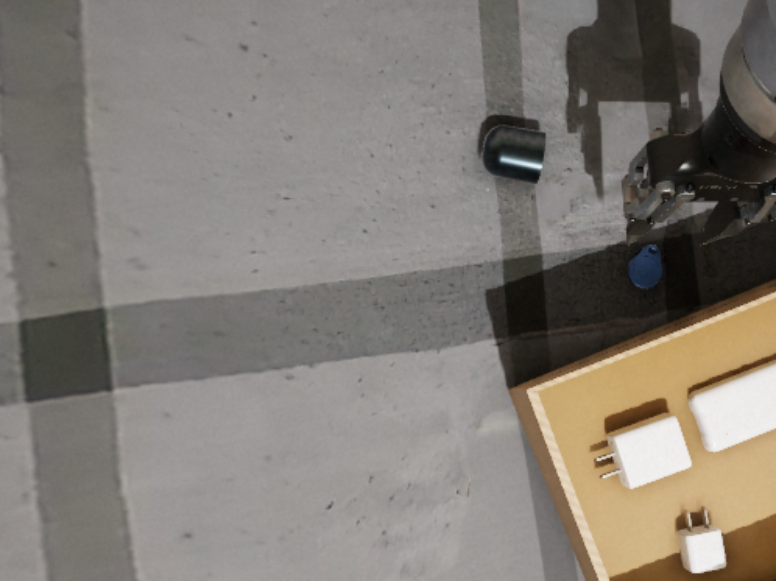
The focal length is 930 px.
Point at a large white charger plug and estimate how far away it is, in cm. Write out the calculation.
Pixel: (653, 450)
Opposite edges: (614, 463), (683, 437)
Span in the image = sqrt((683 - 614)**2 + (463 - 437)**2) = 74 px
Actual span ~ 5.2 cm
Depth = focal length * actual span / span in the image = 930 * 5.2 / 74 = 65.4 cm
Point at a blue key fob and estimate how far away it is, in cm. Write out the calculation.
Pixel: (645, 262)
Opposite edges: (645, 247), (645, 289)
Span in the image = 289 - 247 = 42 px
Actual span ~ 3.1 cm
Depth = focal length * actual span / span in the image = 930 * 3.1 / 42 = 68.6 cm
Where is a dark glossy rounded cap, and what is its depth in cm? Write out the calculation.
Pixel: (513, 145)
Opposite edges: (483, 148), (543, 158)
Span in the image = sqrt((543 - 483)**2 + (158 - 148)**2) = 61 px
Actual span ~ 4.3 cm
Depth = focal length * actual span / span in the image = 930 * 4.3 / 61 = 65.6 cm
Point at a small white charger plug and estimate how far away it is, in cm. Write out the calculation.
Pixel: (694, 547)
Opposite edges: (679, 543), (721, 536)
Span in the image = sqrt((721 - 679)**2 + (543 - 536)**2) = 43 px
Actual span ~ 3.0 cm
Depth = focal length * actual span / span in the image = 930 * 3.0 / 43 = 64.9 cm
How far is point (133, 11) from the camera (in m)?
0.63
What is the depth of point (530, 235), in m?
0.67
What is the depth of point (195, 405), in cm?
63.8
